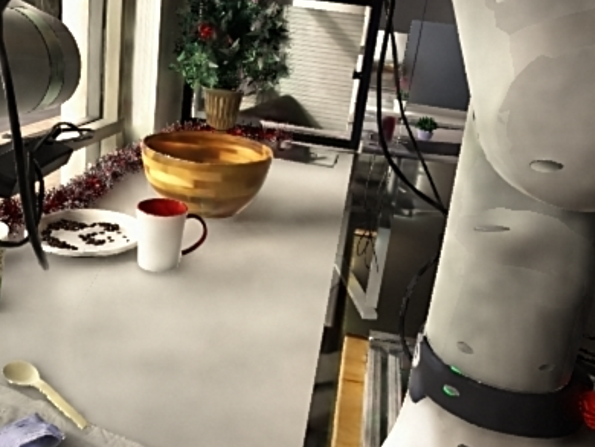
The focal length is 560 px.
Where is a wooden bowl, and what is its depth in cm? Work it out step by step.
Location: (202, 165)
Opposite edges: (146, 174), (266, 174)
Apparent size = 266 - 146 = 120 px
Physical size ≈ 26.2 cm
Distance from the camera = focal length · physical size / apparent size = 560 · 26.2 / 120 = 122.3 cm
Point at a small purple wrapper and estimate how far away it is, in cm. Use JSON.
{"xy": [20, 429], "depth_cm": 58.4}
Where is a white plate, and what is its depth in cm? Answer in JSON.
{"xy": [96, 220], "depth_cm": 116.0}
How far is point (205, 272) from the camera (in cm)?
100.7
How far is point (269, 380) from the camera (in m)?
0.735
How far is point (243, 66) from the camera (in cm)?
170.9
